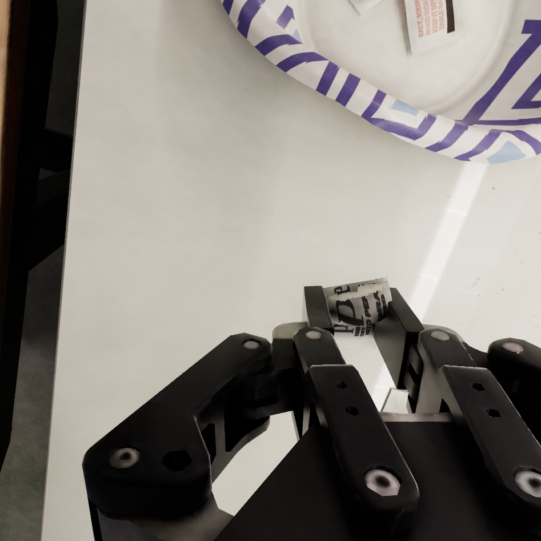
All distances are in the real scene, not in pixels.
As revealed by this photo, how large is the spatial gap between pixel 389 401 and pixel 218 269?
13.8 centimetres

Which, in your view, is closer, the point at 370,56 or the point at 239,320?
the point at 370,56

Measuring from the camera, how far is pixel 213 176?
0.735 feet

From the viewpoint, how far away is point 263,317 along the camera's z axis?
25.4 cm

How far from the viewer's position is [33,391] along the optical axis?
4.171 feet

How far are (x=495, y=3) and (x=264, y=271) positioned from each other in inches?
6.52

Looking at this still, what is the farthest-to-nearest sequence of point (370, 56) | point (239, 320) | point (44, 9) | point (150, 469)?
point (44, 9) > point (239, 320) > point (370, 56) > point (150, 469)

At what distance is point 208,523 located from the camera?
0.256ft

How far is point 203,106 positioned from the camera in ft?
0.70

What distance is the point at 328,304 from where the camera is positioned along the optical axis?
162 mm

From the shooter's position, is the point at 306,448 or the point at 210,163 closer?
the point at 306,448

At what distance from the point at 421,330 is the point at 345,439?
66 mm

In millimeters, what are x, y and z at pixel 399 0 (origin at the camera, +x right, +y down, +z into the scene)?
(57, -119, 195)

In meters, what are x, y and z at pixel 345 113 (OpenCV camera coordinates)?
(0.037, -0.077, 0.216)

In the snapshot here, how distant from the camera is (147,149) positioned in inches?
8.59

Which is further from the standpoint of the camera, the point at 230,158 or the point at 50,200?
the point at 50,200

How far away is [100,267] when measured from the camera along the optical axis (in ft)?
0.79

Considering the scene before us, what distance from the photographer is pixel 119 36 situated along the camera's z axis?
0.20 metres

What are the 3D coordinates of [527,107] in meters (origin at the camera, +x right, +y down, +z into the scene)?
(0.114, -0.073, 0.196)

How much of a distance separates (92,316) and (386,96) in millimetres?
192

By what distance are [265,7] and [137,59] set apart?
2.64 inches

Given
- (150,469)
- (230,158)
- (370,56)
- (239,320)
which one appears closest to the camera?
(150,469)
